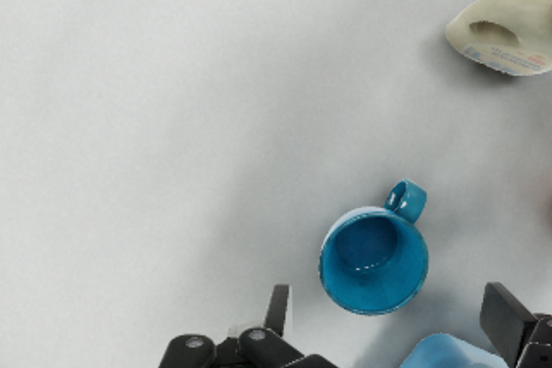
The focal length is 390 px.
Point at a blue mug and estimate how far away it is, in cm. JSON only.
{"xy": [367, 277], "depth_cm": 23.5}
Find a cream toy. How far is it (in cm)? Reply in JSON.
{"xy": [537, 47], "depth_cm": 14.5}
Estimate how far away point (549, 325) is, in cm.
10.8
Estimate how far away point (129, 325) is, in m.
0.260
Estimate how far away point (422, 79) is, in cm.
21.2
